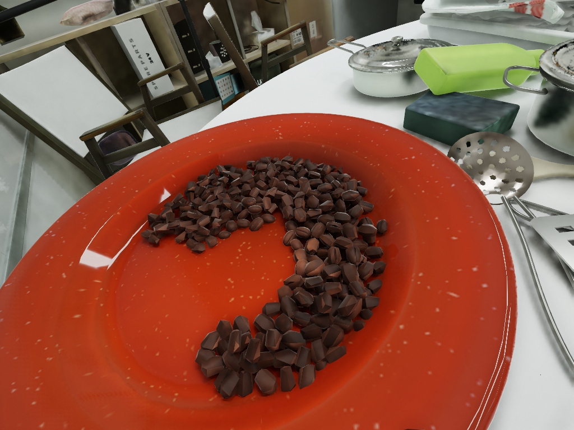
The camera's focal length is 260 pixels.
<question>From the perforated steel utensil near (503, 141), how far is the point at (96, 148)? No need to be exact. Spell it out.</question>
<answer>Forty-one inches</answer>
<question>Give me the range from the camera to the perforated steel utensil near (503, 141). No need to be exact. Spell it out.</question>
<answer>Six inches</answer>
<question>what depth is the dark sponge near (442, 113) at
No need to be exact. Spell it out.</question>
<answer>Eight inches</answer>
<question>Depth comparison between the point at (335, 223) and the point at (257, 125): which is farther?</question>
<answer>The point at (257, 125)</answer>
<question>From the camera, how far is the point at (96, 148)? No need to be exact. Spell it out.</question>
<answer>Thirty-four inches</answer>
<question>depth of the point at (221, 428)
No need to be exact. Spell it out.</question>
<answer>Four inches</answer>
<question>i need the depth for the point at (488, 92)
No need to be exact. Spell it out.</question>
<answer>Nine inches</answer>
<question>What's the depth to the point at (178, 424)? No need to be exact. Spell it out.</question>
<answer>Four inches</answer>
